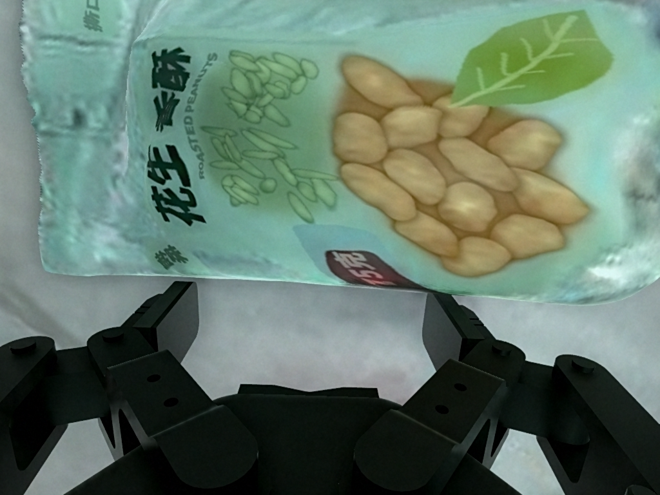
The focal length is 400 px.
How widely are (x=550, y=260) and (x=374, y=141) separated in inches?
2.61

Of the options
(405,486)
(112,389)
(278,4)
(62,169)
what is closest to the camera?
(405,486)

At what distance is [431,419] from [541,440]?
54 mm

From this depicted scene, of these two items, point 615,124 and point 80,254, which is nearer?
point 615,124

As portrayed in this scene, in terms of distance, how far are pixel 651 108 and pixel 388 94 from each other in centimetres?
8.0

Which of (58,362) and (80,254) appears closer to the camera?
(58,362)

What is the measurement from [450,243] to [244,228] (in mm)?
61

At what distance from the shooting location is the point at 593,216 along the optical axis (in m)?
0.12

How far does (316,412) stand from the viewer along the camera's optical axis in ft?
0.26

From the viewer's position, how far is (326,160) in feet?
0.35

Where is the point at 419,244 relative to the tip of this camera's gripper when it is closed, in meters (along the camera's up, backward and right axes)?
(0.023, 0.038, 0.033)

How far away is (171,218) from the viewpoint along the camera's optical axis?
123 mm

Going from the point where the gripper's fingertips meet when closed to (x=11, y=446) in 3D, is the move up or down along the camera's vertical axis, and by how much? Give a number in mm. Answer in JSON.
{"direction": "down", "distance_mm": 19}

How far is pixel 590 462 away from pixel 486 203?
6.6cm

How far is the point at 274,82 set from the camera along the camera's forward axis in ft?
0.34

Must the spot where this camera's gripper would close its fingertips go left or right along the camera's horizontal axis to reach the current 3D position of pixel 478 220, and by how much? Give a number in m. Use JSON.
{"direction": "right", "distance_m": 0.050}

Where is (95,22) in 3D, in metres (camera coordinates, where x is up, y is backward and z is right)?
(0.070, -0.124, -0.073)

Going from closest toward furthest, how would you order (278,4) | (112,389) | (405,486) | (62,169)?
(405,486), (112,389), (278,4), (62,169)

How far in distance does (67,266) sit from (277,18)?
0.11 m

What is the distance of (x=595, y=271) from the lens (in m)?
0.13

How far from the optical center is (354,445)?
7.2 centimetres

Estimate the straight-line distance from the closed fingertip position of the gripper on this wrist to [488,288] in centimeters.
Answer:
6.5

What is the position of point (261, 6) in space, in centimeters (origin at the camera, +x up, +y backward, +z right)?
(6.8, -11.1, -1.9)

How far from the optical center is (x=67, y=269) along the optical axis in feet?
0.47

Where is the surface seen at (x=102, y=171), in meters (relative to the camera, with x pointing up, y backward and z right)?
(0.025, -0.132, -0.076)

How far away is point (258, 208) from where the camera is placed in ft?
0.38

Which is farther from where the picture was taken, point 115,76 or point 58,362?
point 115,76
